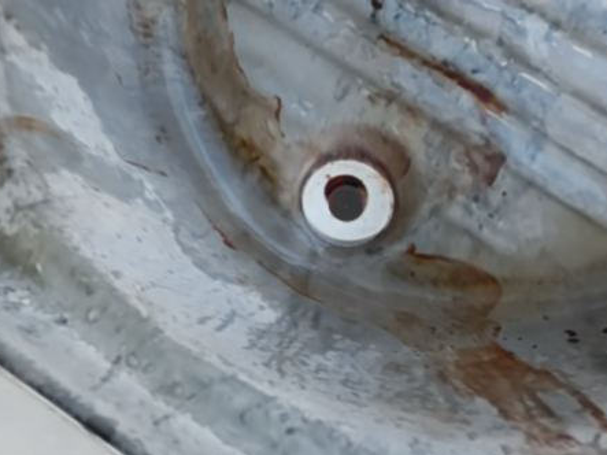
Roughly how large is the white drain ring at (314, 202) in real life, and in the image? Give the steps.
Actual size ~ 6.3 cm
Opposite edges: (303, 203), (390, 203)
Apparent size = 390 - 303 = 87 px
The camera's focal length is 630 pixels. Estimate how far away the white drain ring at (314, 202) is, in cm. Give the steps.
Depth = focal length * actual size / apparent size = 630 * 6.3 / 87 = 45.6 cm
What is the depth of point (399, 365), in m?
0.37
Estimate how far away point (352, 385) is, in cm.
32.8
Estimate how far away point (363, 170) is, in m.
0.46
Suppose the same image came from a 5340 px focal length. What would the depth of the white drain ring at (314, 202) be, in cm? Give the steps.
Depth = focal length * actual size / apparent size = 5340 * 6.3 / 87 = 386.7 cm
